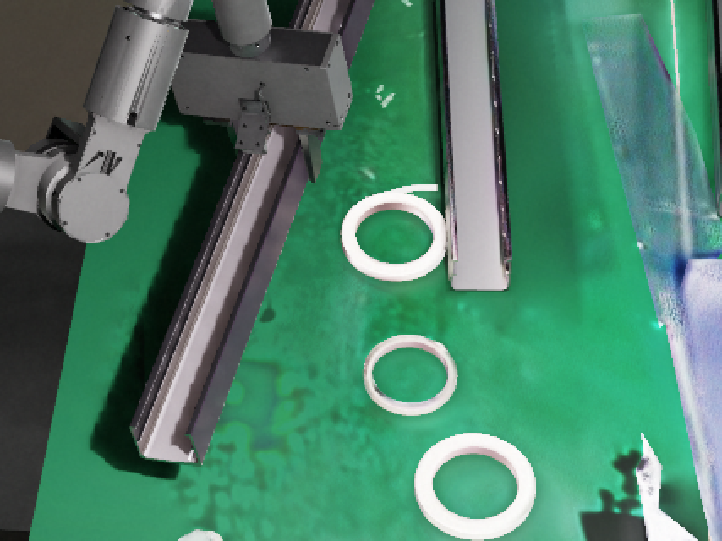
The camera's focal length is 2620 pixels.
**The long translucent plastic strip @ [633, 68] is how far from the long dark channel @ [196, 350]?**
About 0.61 metres

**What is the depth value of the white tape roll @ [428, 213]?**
About 2.55 metres

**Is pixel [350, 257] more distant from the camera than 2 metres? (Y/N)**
Y

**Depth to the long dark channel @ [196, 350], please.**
About 2.35 metres

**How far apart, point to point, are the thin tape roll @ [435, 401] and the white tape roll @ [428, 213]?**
About 0.22 metres

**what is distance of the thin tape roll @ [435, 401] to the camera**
About 2.41 metres

